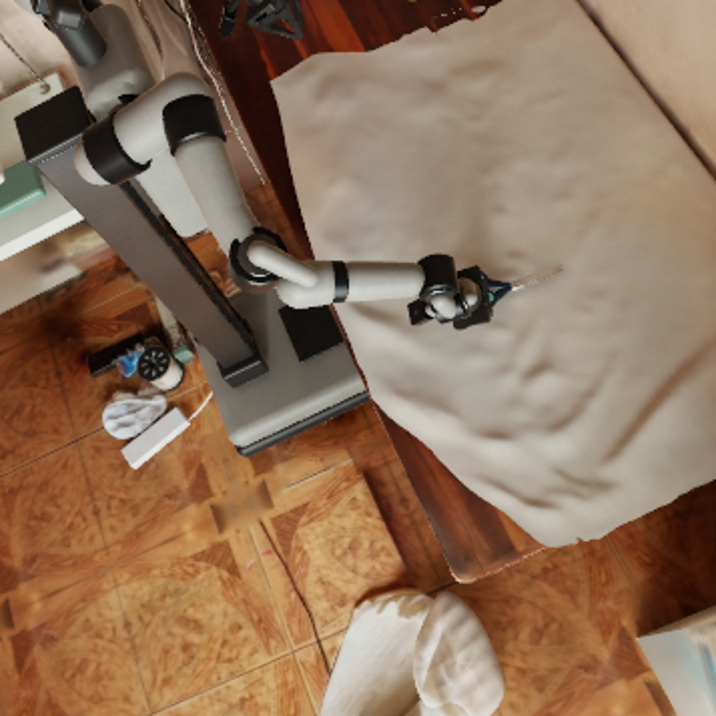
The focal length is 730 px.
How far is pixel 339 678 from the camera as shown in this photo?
1.935m

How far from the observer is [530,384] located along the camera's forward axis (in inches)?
52.54

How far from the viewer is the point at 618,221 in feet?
4.711

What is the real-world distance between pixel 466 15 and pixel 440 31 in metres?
0.068

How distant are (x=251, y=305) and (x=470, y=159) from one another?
92.6cm

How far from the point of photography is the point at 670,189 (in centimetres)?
144.2

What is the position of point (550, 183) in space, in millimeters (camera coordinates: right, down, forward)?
(376, -338, 1497)

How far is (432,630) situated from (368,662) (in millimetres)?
247

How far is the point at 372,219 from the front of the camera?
60.64 inches

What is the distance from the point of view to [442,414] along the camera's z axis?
1335 millimetres

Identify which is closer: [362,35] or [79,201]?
[79,201]

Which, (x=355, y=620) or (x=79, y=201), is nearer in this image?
(x=79, y=201)

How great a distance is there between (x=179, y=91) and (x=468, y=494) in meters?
0.802

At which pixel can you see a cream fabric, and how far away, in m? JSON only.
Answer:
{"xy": [622, 412], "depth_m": 1.292}

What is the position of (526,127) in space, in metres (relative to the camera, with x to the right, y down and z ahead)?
(0.340, -0.464, 1.558)

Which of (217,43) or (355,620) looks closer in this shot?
(217,43)

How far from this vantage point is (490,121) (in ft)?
5.181

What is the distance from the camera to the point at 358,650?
1955mm
